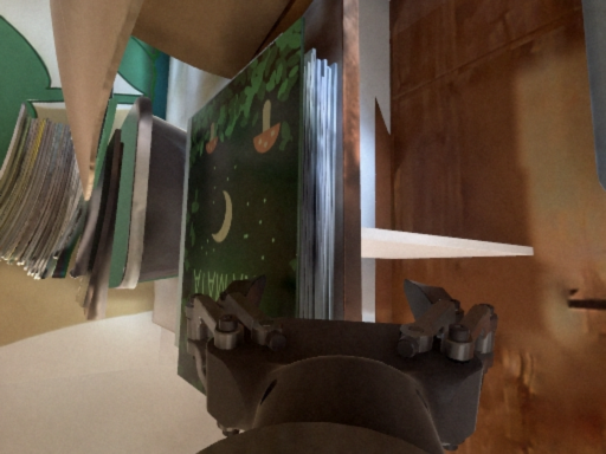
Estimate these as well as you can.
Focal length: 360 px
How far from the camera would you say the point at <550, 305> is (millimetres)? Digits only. 780
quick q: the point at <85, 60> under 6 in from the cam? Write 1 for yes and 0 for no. 0
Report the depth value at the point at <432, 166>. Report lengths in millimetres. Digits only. 1057
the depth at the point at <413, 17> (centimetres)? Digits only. 116.6
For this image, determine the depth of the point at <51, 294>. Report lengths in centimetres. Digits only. 65.3
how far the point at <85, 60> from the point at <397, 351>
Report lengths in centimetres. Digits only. 22.7
